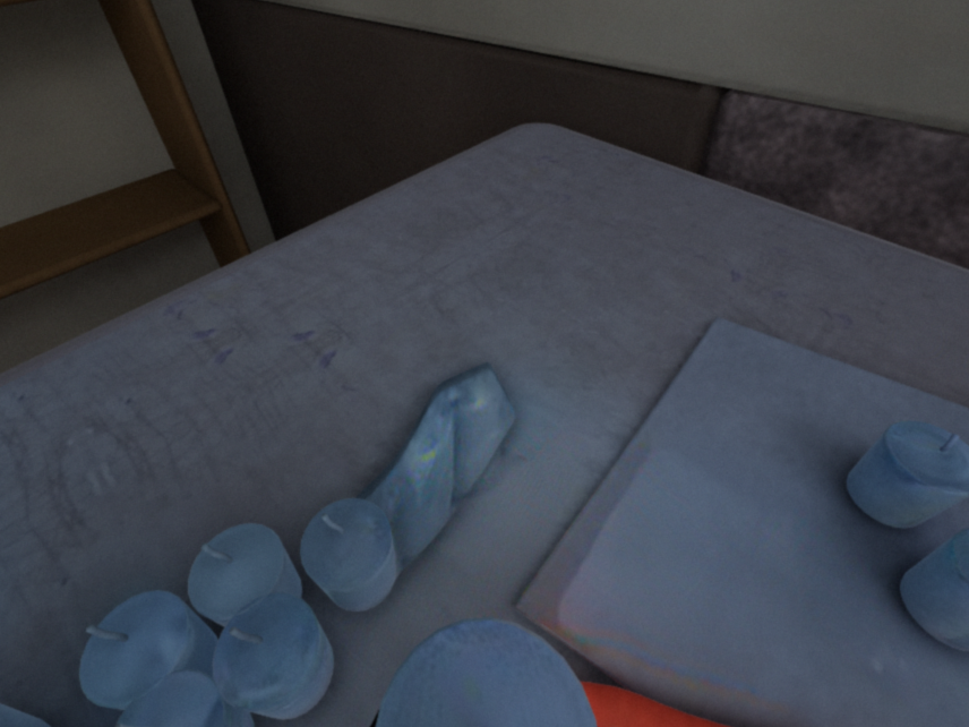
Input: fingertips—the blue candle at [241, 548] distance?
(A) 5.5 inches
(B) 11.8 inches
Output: (A)
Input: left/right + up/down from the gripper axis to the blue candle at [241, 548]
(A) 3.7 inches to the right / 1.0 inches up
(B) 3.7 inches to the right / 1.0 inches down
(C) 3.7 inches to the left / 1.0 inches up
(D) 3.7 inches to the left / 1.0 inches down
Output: (D)
